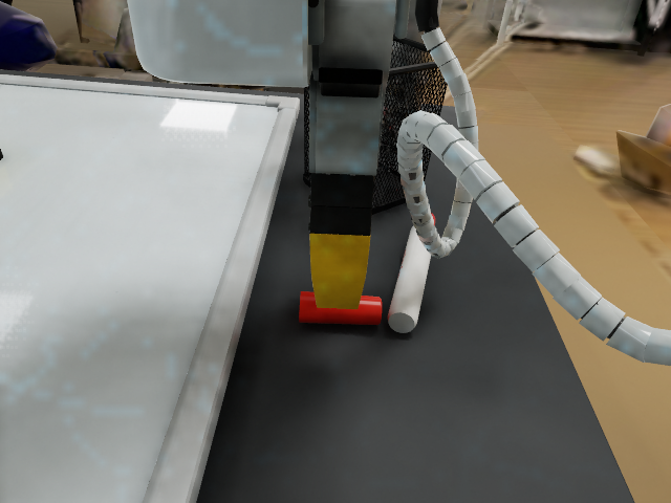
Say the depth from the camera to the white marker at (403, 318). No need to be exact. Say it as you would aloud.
twenty-nine centimetres
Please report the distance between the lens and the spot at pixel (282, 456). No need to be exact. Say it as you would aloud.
twenty-three centimetres
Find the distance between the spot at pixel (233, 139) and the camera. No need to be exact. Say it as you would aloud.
forty-six centimetres
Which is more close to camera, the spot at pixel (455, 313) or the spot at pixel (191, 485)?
the spot at pixel (191, 485)
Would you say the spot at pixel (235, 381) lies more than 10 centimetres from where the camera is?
yes
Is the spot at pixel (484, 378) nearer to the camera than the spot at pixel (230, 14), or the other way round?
the spot at pixel (230, 14)
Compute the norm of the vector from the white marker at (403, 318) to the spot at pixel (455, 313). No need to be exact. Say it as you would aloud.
four centimetres
